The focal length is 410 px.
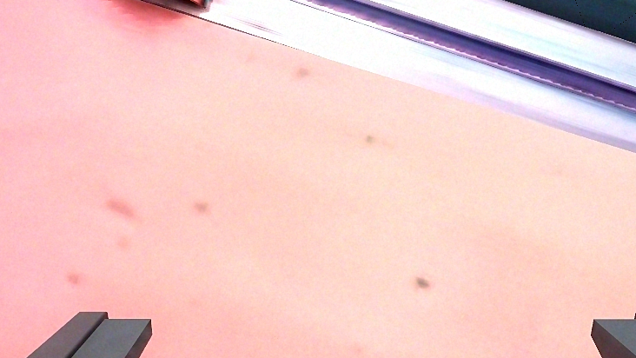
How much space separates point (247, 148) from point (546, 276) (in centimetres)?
11.2

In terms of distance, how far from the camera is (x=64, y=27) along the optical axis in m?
0.142

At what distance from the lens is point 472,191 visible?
144mm

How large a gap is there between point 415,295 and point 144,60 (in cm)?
12.4

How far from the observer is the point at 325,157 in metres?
0.143

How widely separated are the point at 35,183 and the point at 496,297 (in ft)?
0.533

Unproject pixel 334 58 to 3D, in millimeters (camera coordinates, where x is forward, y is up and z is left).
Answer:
(145, 42, -6)

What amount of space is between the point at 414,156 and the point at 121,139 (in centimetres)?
10.1

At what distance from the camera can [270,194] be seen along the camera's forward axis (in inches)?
5.58

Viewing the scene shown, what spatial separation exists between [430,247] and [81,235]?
4.69 inches

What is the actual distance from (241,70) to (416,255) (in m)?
0.088

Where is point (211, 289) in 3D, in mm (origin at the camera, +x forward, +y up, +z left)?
(140, -38, 36)

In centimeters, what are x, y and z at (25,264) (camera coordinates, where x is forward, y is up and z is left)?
(13.9, -2.9, 9.9)

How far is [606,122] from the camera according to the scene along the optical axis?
14.6 centimetres

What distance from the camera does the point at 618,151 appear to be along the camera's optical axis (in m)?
0.145

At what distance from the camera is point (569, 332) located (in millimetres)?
143

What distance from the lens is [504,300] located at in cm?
14.2

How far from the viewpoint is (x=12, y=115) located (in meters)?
0.140
